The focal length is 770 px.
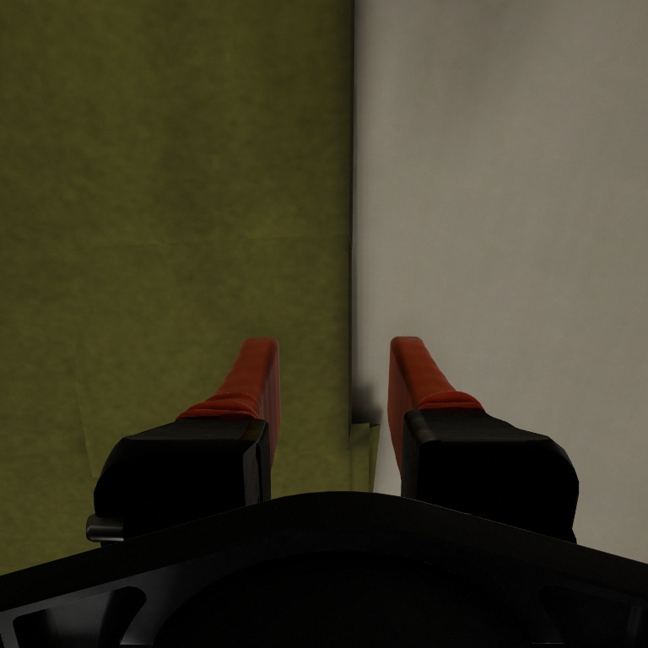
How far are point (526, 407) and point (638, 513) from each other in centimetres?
7.2

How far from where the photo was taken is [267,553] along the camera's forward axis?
100mm

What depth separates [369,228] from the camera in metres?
0.217

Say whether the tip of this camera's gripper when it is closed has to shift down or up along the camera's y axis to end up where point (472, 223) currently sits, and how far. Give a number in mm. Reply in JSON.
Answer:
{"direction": "up", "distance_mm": 42}

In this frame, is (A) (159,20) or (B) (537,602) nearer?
(B) (537,602)

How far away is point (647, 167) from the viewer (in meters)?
0.216

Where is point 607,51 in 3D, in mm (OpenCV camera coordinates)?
(73, -70, 198)

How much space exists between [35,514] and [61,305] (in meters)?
0.079

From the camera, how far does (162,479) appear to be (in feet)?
0.397

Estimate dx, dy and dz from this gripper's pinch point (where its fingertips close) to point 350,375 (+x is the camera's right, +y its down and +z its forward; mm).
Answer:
(6, 2, 40)

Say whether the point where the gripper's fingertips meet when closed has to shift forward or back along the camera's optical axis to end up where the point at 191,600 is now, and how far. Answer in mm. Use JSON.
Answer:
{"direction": "back", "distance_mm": 90}

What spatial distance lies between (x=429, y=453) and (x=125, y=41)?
122 mm

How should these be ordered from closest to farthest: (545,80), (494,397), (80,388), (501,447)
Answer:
(501,447) < (545,80) < (80,388) < (494,397)

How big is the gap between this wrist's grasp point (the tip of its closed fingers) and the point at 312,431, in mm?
50

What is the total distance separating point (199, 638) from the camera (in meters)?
0.096

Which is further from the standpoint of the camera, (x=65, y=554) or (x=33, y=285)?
(x=65, y=554)

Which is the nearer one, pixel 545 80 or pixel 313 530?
pixel 313 530

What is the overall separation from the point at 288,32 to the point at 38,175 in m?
0.072

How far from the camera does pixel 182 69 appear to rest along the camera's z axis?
0.609ft

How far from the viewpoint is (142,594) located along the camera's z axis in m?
0.107

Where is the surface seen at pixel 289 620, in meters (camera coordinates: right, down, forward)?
(-0.004, 0.035, 0.091)

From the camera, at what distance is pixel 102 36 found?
18.0 centimetres

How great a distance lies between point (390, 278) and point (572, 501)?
0.362 feet

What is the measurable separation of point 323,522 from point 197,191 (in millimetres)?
124

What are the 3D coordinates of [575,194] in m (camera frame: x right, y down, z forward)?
(0.071, -0.036, 0.218)

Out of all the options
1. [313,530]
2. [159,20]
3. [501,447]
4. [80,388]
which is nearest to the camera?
[313,530]

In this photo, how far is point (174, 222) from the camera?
0.206 metres
